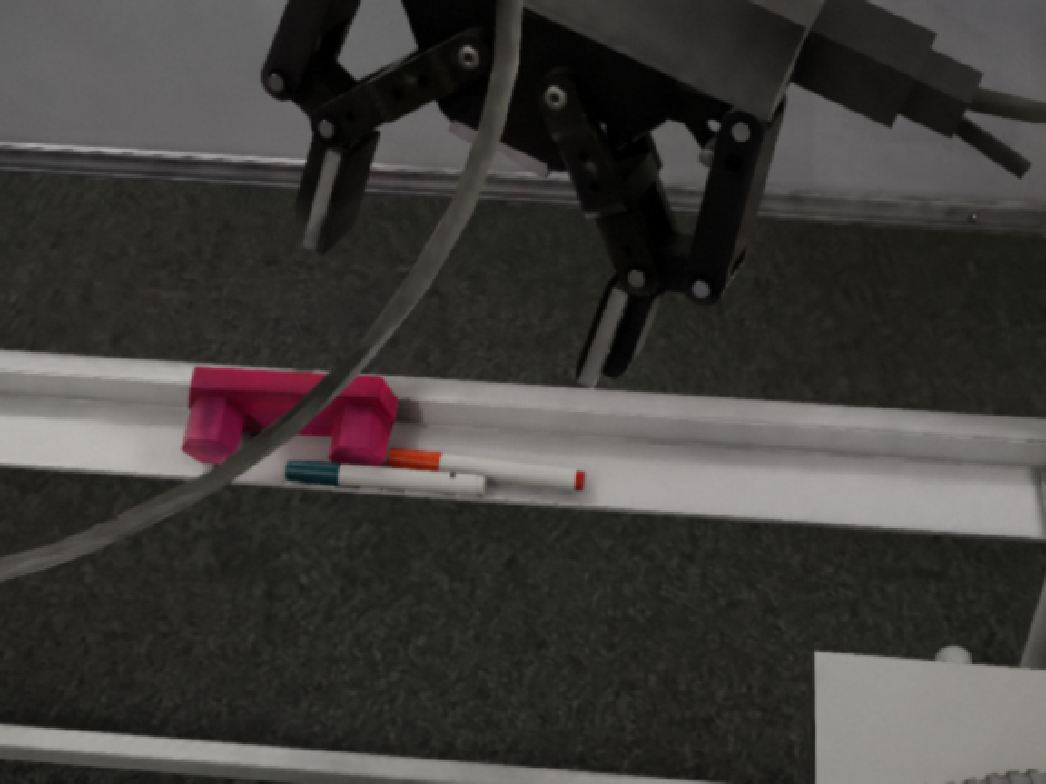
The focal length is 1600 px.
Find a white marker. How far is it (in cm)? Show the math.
Position in the image: (578, 481)
Edges: (439, 464), (584, 481)
Span in the image = sqrt((584 - 439)^2 + (481 - 464)^2) = 146 px
Actual span: about 10.0 cm
Depth = focal length * actual span / span in the image = 1600 * 10.0 / 146 = 109.6 cm
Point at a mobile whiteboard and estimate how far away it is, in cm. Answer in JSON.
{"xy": [848, 463], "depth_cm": 110.9}
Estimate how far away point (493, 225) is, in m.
2.436
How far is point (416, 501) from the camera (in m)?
2.001
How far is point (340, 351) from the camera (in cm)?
221.6
